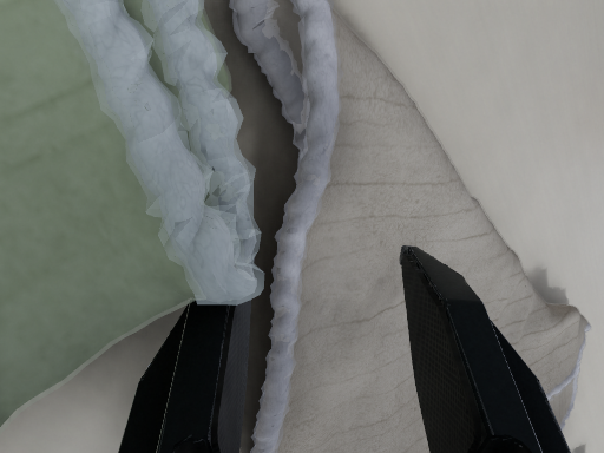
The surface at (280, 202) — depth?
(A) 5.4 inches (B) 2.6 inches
(A) 5.4 inches
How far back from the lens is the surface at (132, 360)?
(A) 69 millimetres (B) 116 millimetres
(B) 116 millimetres
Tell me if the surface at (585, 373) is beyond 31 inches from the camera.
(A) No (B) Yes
(A) No
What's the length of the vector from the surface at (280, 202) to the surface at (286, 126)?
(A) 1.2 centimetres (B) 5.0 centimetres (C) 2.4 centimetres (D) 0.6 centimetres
(C) 2.4 centimetres
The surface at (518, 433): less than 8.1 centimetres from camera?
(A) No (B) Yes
(B) Yes
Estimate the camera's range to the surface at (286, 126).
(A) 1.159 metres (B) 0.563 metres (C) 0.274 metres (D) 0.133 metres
(D) 0.133 metres
